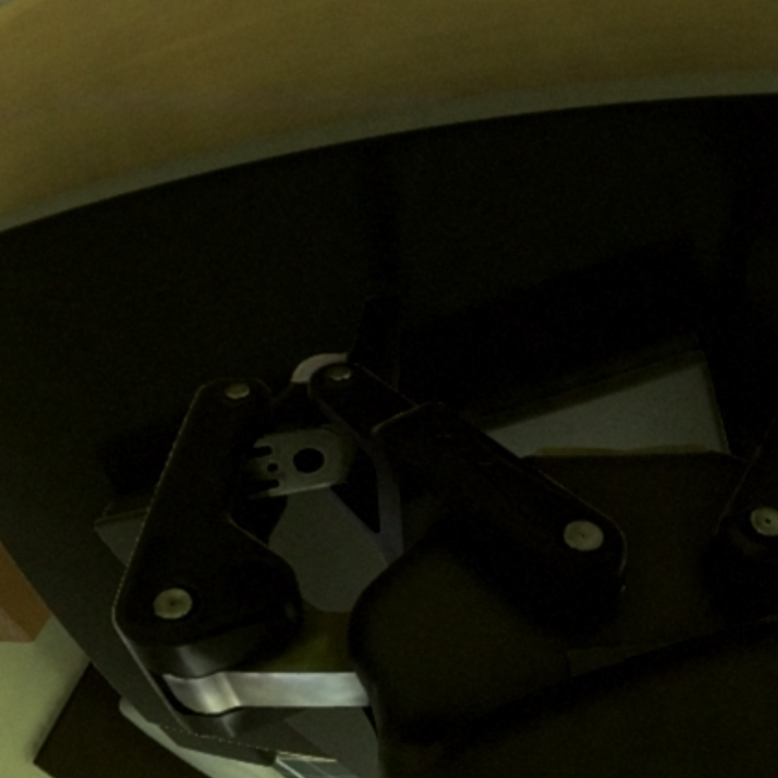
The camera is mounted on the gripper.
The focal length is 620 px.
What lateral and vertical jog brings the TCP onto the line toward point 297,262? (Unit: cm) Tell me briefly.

Needs 7.2cm to the left and 1.3cm up to point at point 297,262.

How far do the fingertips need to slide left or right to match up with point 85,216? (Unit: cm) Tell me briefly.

Roughly 14.6cm to the left.

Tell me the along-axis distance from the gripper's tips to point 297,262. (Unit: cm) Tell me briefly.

That'd be 0.6cm.

